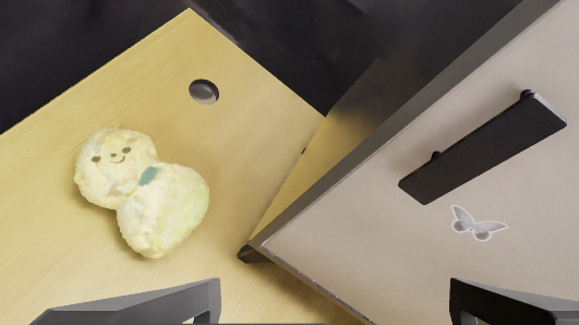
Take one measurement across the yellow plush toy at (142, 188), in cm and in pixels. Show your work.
Actual size ≈ 20.1 cm
Opposite edges: (89, 135), (188, 234)
Apparent size = √((188 - 89)² + (234 - 135)²) = 140 px
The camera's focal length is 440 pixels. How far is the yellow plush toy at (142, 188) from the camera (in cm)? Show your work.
Depth = focal length · actual size / apparent size = 440 · 20.1 / 140 = 63.2 cm
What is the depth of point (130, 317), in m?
0.10
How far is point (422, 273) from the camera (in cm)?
50.6
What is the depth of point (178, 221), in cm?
63.4
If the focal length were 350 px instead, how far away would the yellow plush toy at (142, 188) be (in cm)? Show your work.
Depth = focal length · actual size / apparent size = 350 · 20.1 / 140 = 50.3 cm
